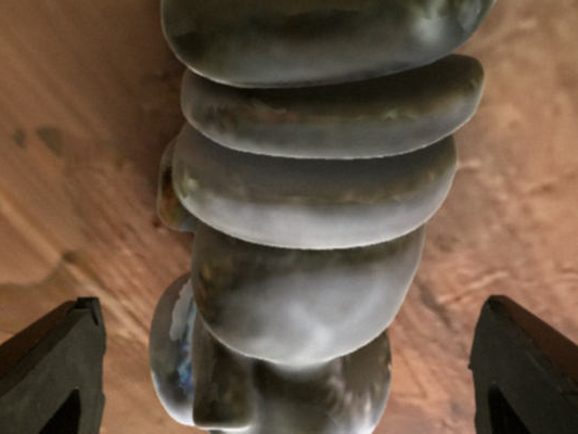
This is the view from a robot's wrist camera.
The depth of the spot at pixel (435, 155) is 80 millimetres.
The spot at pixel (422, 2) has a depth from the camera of 66 millimetres.
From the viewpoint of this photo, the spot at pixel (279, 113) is 68 millimetres away.
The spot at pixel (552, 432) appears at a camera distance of 69 millimetres.
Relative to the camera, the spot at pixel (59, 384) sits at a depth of 84 millimetres.
